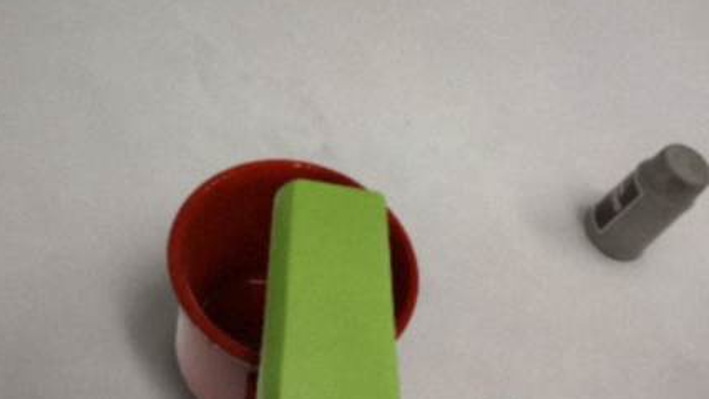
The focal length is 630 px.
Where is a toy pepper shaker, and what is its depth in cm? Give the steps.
Location: (640, 220)
Opposite edges: (597, 249), (697, 152)
Span in the image = √((697 − 597)² + (249 − 152)²) = 139 px
Physical span ≈ 7.7 cm
Depth = focal length × physical span ÷ span in the image = 630 × 7.7 ÷ 139 = 34.9 cm
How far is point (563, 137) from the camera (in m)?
0.44
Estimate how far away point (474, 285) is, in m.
0.35
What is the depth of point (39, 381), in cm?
26.0
